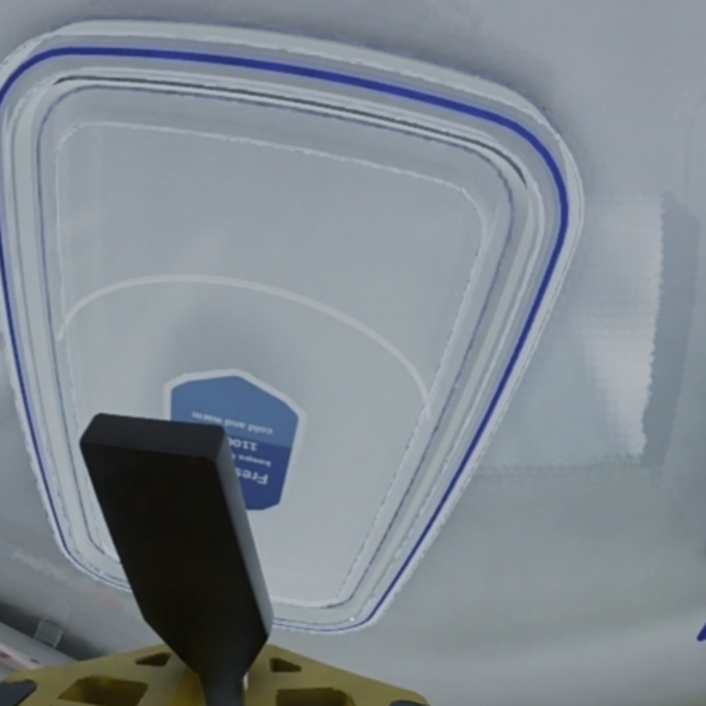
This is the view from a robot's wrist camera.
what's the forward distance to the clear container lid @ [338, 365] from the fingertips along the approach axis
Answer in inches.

Approx. 1.5 inches

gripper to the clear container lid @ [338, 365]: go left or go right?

Right

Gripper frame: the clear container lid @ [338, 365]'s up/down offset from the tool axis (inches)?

Up by 2.0 inches

